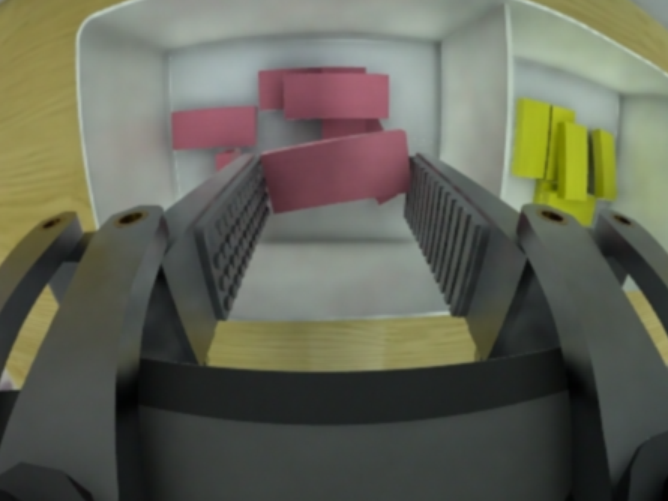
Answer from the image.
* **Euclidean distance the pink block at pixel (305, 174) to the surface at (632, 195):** 0.218m
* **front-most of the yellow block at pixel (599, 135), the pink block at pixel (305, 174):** the pink block
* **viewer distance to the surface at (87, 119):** 0.080m
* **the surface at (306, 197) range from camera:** 0.098m
